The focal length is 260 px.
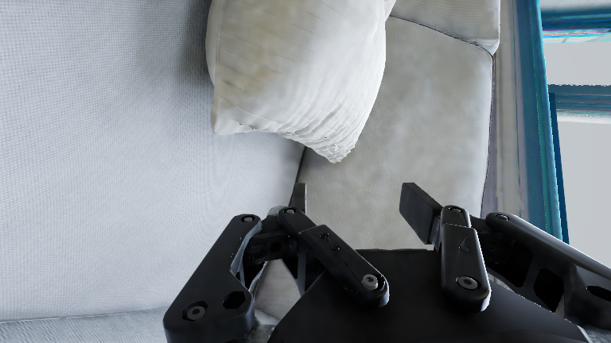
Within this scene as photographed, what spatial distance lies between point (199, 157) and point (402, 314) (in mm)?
229

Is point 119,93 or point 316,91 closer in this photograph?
point 119,93

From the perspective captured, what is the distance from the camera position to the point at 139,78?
0.592 feet

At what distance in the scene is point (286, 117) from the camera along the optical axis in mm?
216

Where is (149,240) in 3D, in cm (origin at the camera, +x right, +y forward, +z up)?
(-13.3, 22.2, -5.9)

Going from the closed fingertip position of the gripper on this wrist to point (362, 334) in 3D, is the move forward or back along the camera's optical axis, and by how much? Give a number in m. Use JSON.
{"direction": "back", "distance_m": 0.106}

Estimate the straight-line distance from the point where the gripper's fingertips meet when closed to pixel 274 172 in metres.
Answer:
0.280

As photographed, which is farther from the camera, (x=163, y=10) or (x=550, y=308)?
(x=163, y=10)

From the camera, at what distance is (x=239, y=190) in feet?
1.098

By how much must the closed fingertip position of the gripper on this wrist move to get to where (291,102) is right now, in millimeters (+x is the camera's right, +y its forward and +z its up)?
(-42, 35, 69)

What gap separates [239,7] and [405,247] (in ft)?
1.646

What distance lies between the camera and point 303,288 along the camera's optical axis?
10.4cm

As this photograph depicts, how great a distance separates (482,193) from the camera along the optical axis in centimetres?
64.0

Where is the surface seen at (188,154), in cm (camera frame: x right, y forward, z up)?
(-10.8, 23.7, 1.6)

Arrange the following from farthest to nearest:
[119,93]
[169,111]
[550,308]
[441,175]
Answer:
1. [441,175]
2. [169,111]
3. [119,93]
4. [550,308]

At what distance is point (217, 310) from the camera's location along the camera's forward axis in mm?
69

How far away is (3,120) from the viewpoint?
0.406 ft

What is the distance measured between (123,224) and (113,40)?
12.7 centimetres

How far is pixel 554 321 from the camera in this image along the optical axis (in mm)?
69

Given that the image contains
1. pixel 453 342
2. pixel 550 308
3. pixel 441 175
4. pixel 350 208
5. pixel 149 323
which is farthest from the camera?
pixel 441 175

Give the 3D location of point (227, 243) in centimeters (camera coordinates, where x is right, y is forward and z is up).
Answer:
(-2.9, 9.7, -2.7)

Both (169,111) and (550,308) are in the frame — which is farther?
(169,111)

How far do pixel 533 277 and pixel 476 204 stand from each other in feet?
2.007

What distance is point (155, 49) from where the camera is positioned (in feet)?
0.617

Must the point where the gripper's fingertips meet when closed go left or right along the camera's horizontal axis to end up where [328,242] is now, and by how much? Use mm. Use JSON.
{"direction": "left", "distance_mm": 23}

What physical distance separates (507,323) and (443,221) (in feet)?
0.162

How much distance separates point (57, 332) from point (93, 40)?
0.626 ft
